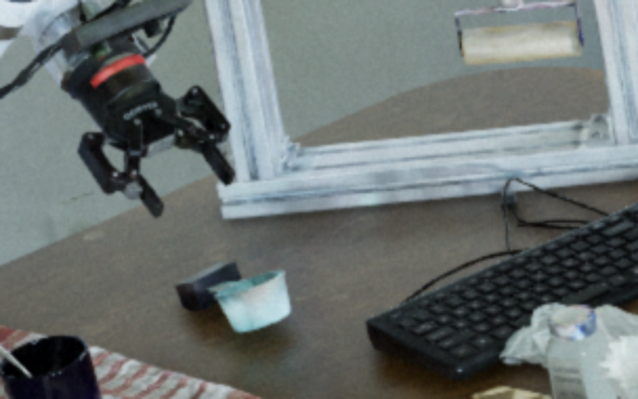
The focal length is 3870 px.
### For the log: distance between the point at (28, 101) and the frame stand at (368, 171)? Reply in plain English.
The distance of the point at (28, 101) from the frame stand at (368, 171) is about 5.1 ft.

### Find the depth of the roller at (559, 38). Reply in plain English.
The roller at (559, 38) is at a depth of 12.5 ft.

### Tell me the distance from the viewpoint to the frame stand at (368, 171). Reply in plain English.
The frame stand at (368, 171) has a depth from the camera of 12.7 ft.

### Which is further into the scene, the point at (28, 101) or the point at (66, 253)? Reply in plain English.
Depth comparison of the point at (28, 101) and the point at (66, 253): the farther is the point at (28, 101).

